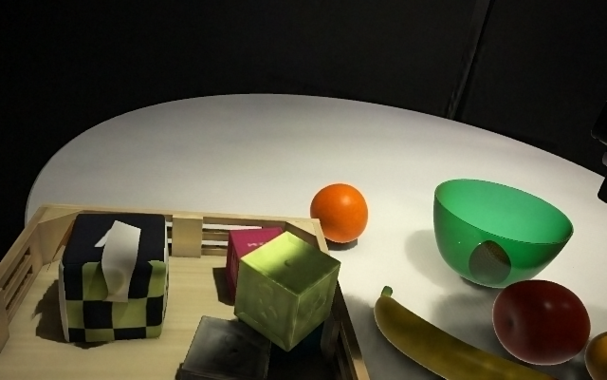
Of the red apple at x=556, y=337 and the green bowl at x=473, y=211, is the latter farther from the camera?
=> Yes
Distance from the spot at x=596, y=68 to the red apple at x=556, y=337? I need it in inches.
=> I'd say 53.2 inches.
Please compute the straight-line distance between the spot at x=358, y=163 and the light green cube at x=289, y=290. I need it in inches.
=> 21.3 inches
I'm trying to tell which is farther from the camera, the toy orange at x=338, y=226 or the yellow banana at x=470, y=360.
=> The toy orange is the more distant one.
Where along the depth axis is the spot at x=35, y=86, counting from the camera? I need it in inches.
=> Approximately 49.4 inches.
